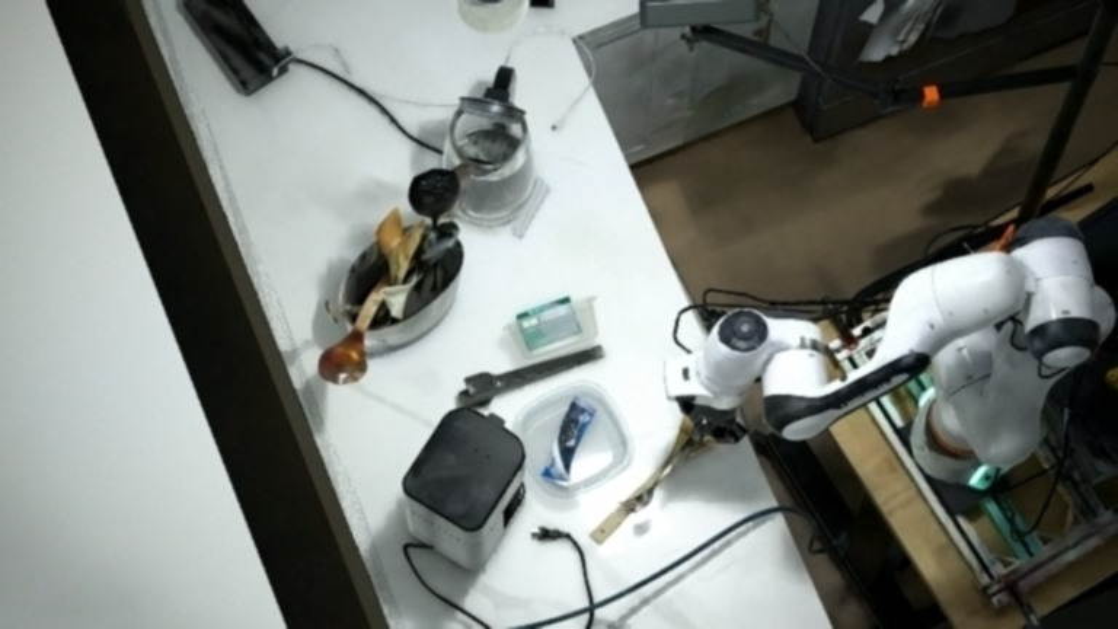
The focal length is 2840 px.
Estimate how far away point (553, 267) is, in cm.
457.2
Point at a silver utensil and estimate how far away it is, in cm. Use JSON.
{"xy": [478, 399], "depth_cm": 450.0}
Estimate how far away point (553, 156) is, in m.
4.631
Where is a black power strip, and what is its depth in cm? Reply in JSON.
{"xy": [267, 61], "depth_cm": 463.6}
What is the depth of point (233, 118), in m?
4.645
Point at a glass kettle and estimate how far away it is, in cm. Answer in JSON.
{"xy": [502, 190], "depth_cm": 444.7}
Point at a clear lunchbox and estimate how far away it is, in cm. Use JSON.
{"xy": [606, 438], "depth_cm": 448.2}
